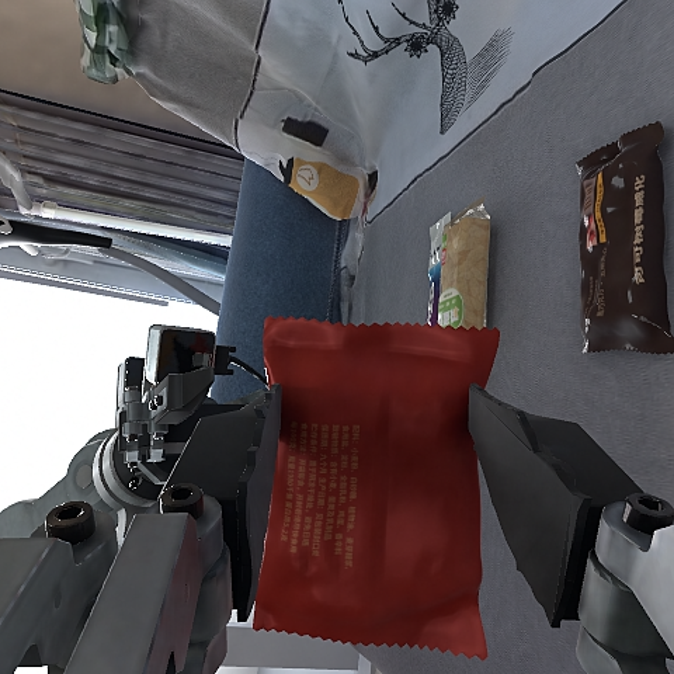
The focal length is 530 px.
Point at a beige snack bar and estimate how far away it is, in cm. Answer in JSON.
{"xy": [459, 264], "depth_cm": 41.4}
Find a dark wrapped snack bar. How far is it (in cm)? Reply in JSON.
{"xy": [636, 229], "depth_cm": 26.6}
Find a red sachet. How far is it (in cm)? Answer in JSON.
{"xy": [412, 493], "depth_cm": 12.6}
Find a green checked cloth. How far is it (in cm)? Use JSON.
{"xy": [111, 37], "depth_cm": 70.4}
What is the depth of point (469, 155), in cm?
48.0
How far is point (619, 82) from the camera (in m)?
0.32
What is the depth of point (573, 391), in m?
0.31
